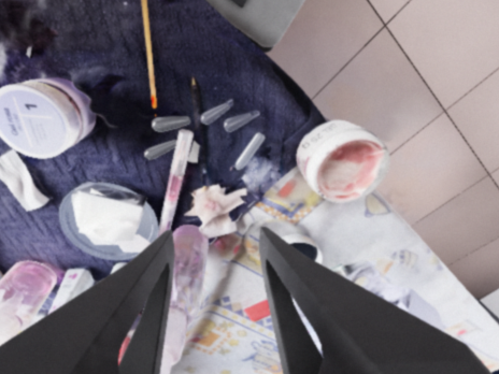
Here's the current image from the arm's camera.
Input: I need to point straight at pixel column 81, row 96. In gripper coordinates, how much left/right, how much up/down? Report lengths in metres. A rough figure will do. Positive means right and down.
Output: -0.10, -0.05
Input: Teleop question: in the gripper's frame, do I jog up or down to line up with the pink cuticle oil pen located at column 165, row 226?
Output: down
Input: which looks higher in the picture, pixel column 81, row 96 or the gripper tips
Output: Pixel column 81, row 96.
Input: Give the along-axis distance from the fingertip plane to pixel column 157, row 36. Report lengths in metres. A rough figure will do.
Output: 0.12
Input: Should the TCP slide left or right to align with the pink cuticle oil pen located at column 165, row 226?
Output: left
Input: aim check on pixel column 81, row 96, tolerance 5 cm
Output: No.
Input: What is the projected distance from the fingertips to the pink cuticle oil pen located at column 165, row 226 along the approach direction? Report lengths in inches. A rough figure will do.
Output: 4
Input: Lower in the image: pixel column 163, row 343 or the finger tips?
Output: Pixel column 163, row 343.
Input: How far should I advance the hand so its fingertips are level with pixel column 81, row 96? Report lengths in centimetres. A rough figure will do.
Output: 11
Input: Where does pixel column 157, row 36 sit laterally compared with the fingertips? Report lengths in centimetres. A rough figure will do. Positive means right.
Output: -4
